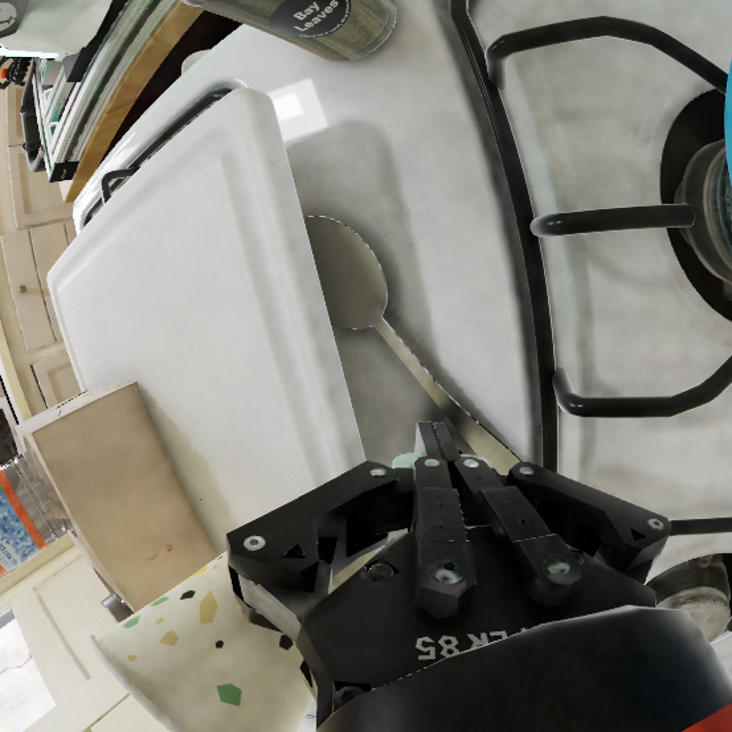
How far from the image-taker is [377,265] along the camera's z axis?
0.482 feet

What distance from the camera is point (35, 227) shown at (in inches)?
40.29

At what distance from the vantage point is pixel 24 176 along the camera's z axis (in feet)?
3.140

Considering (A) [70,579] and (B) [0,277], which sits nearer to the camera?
(A) [70,579]

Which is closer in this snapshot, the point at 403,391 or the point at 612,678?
the point at 612,678

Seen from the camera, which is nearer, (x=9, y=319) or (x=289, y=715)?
(x=289, y=715)

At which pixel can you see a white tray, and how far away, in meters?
[223, 268], 0.141 meters

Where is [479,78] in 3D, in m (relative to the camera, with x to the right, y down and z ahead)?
(0.042, -0.103, 0.107)

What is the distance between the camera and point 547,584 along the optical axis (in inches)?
2.54

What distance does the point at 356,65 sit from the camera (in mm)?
125

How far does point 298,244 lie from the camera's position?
127 mm

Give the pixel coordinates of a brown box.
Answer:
(129, 462)

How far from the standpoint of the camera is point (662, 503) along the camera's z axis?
14.8cm

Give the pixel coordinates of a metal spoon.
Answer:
(366,299)

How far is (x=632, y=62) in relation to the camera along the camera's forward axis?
3.69 inches

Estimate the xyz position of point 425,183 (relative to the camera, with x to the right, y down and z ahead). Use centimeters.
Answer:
(2.3, -6.9, 13.4)

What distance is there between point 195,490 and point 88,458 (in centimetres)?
7.4

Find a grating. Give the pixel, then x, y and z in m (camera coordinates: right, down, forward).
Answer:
(556,225), at (0.054, -0.040, 0.095)

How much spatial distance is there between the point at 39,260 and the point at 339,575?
5.228 ft

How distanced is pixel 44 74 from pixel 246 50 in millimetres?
519

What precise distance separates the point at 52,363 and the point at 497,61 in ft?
5.083
